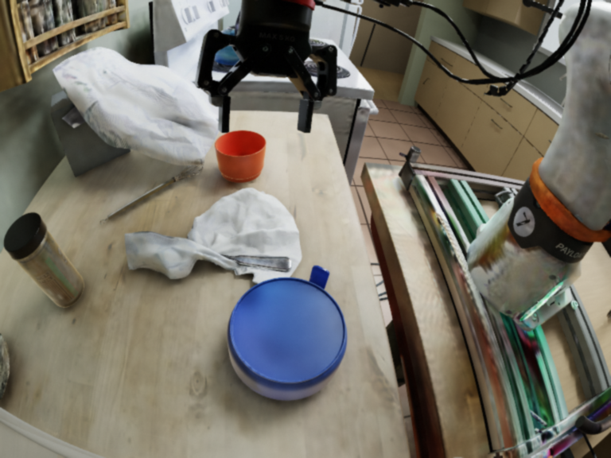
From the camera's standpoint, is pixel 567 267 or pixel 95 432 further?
pixel 567 267

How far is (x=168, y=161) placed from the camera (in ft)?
1.232

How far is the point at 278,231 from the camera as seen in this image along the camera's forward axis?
333 millimetres

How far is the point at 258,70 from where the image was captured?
0.841ft

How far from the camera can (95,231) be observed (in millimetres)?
318

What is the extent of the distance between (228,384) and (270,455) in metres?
0.074

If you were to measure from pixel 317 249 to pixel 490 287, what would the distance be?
0.228 metres

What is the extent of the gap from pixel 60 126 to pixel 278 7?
0.372 metres

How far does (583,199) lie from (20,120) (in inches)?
29.78

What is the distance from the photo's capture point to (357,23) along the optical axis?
4.504 ft

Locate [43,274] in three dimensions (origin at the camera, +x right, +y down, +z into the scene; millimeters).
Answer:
(-254, 44, 198)

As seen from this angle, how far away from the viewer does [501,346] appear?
0.277 m

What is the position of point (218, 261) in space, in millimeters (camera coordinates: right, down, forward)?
(-92, 34, 298)

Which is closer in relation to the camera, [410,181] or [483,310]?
[483,310]

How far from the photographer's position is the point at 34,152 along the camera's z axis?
1.106ft

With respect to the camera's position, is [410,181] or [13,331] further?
[410,181]

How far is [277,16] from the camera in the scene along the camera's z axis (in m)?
0.215
